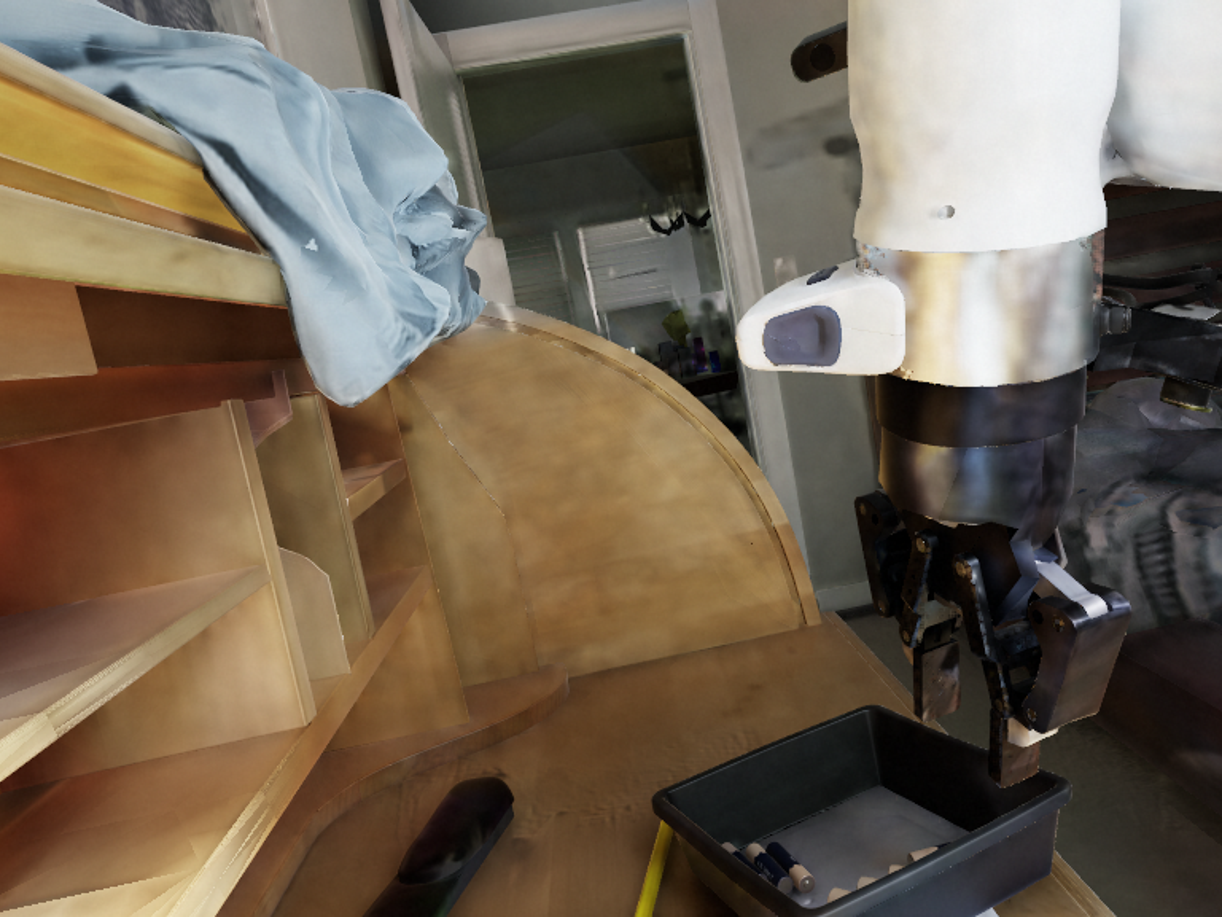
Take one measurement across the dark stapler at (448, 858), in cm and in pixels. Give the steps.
Actual size ≈ 4.6 cm
Edges: (417, 837), (474, 876)
Apparent size = √((474 − 417)² + (876 − 837)²) = 69 px
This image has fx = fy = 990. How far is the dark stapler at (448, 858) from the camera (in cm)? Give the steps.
Depth = focal length × actual size ÷ apparent size = 990 × 4.6 ÷ 69 = 66.0 cm
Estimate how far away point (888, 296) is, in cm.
34.0
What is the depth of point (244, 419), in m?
0.468
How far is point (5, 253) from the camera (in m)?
0.192
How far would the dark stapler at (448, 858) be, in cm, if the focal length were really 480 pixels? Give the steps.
Depth = focal length × actual size ÷ apparent size = 480 × 4.6 ÷ 69 = 32.0 cm
